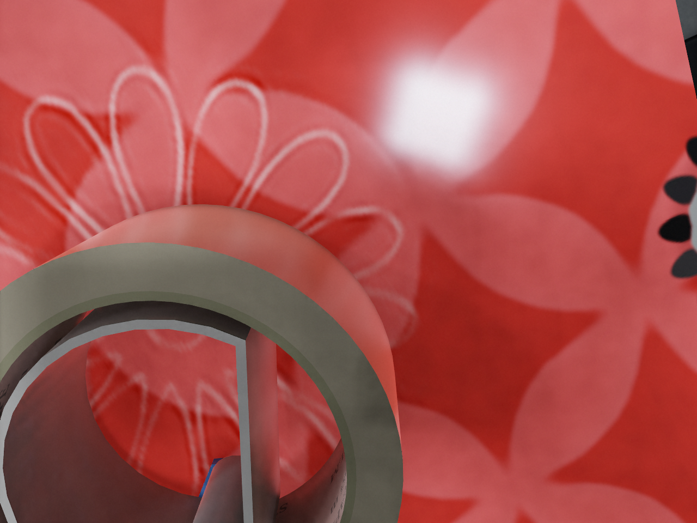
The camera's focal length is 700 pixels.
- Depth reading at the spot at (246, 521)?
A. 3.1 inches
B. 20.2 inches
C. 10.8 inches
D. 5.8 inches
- D. 5.8 inches
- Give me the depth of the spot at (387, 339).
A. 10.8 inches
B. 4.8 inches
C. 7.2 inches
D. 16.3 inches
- C. 7.2 inches
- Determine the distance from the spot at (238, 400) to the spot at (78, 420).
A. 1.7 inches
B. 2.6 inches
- B. 2.6 inches
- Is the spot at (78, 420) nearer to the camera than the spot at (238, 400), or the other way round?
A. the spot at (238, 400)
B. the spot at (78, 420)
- A. the spot at (238, 400)
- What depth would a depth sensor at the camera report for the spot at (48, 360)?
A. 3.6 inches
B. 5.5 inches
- B. 5.5 inches
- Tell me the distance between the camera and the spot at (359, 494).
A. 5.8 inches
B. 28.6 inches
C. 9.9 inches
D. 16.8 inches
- A. 5.8 inches
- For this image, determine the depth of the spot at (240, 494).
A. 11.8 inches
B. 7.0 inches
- B. 7.0 inches
